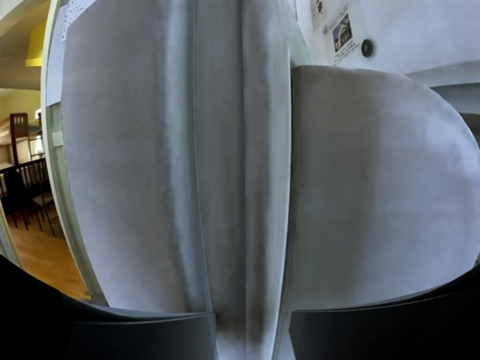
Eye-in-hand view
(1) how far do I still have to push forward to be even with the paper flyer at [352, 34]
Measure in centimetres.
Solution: The paper flyer at [352, 34]: 25.5 centimetres.
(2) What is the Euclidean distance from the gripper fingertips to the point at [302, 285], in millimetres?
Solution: Around 33 millimetres, I'd say.
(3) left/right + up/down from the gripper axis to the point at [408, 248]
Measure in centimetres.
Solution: Go 7.2 centimetres right and 2.1 centimetres up.
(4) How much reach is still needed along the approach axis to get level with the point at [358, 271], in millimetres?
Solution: About 16 millimetres along the axis.
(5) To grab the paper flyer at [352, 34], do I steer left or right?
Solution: Right, as far as I can tell.
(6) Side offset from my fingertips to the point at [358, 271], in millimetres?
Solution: Roughly 50 millimetres right for the point at [358, 271].
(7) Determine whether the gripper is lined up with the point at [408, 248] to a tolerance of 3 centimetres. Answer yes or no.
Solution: No.
